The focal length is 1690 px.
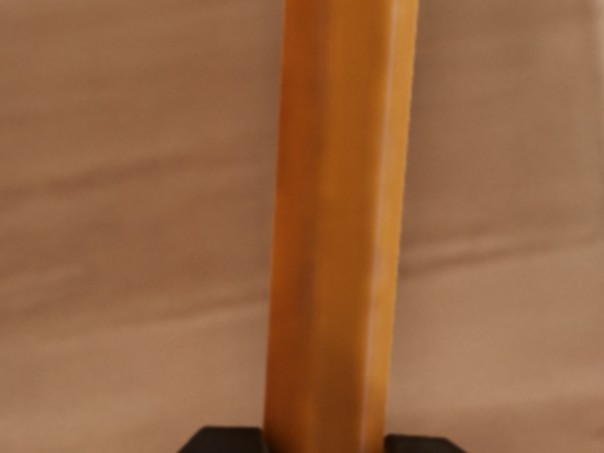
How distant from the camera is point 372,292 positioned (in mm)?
99

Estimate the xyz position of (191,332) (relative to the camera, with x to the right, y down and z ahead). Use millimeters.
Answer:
(-10, 10, 158)

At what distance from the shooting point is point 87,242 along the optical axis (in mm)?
154

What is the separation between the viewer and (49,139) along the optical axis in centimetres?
15.0

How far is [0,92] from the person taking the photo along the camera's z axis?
149 mm

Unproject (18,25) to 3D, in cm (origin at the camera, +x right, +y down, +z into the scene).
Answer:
(-2.5, -1.7, 14.6)

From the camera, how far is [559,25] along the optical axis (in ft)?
0.49

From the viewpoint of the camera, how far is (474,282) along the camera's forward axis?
158mm

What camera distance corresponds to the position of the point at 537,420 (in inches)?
6.42

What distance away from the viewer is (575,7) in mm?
149

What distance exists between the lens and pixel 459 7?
0.15 metres
